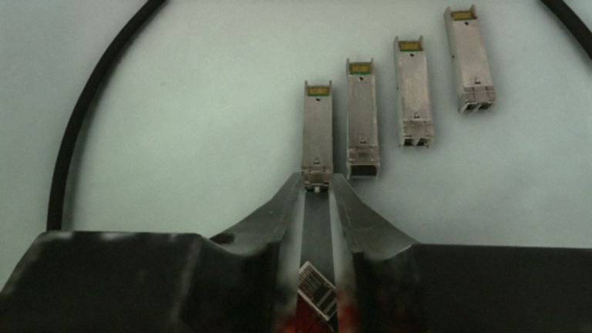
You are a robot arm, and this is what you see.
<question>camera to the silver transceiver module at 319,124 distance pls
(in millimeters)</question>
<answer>156 mm</answer>
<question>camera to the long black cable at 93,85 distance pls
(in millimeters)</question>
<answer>177 mm</answer>
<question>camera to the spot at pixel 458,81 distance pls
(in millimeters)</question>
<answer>163 mm</answer>
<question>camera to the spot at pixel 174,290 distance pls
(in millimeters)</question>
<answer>33 mm</answer>
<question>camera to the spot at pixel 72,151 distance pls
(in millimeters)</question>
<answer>171 mm</answer>
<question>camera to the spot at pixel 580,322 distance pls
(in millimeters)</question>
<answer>30 mm</answer>
